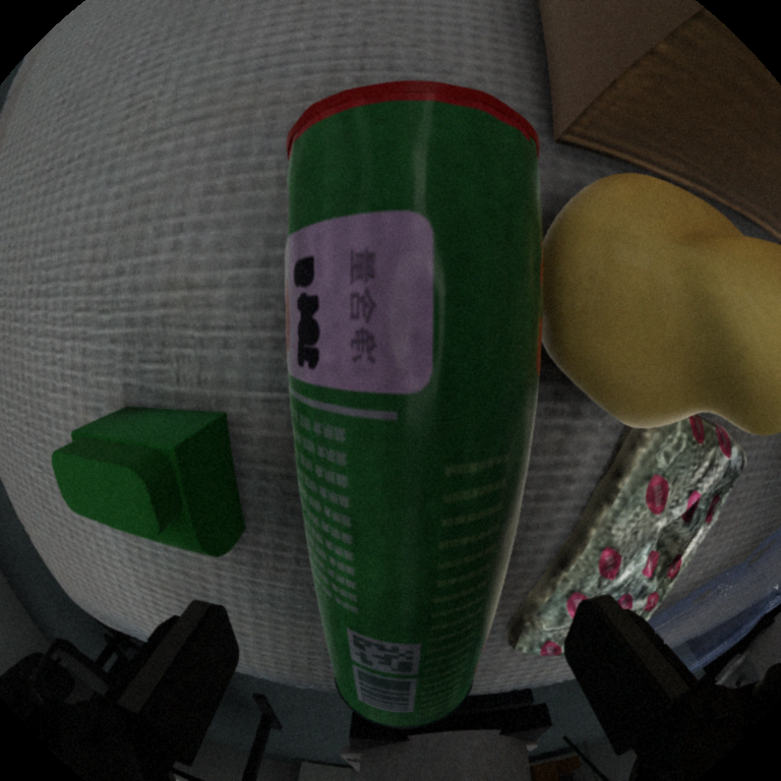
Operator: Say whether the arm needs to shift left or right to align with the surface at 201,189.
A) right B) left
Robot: B
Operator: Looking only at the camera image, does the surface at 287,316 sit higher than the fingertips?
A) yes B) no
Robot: A
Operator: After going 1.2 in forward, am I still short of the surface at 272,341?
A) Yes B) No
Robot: A
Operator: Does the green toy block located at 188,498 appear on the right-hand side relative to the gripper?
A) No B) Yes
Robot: A
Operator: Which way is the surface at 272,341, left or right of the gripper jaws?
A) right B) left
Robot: B
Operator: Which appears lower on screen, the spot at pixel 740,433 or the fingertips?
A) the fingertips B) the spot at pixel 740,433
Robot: A
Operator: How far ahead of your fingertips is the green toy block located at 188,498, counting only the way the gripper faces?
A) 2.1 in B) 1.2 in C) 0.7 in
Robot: B
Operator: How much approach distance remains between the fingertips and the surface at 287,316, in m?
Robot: 0.012 m
